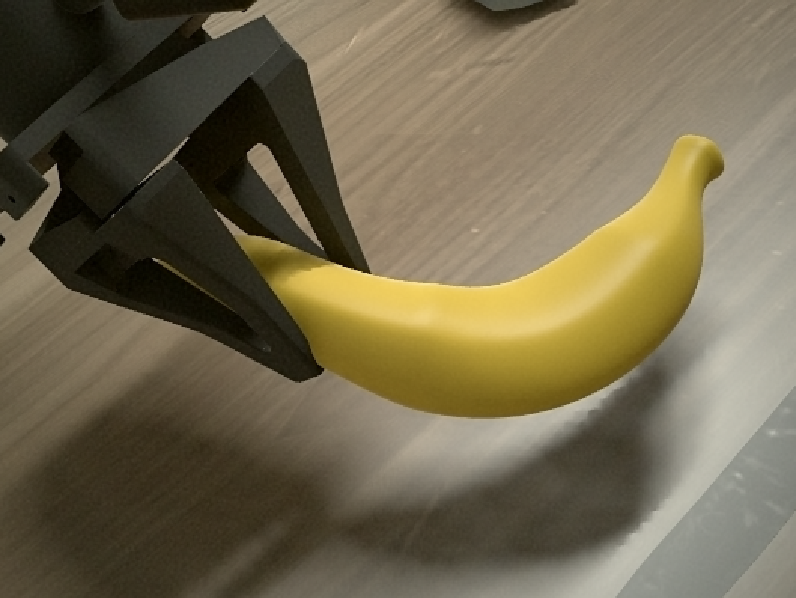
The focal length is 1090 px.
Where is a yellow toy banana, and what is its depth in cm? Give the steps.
Location: (574, 302)
Edge pixels: (308, 341), (702, 254)
Size in pixels = √((702 − 308)² + (341 − 254)²) = 403 px
Actual size ≈ 11.4 cm
Distance from the camera = focal length × actual size / size in pixels = 1090 × 11.4 / 403 = 30.8 cm
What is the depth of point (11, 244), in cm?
44.6
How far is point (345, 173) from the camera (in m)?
0.442
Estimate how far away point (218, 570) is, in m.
0.334
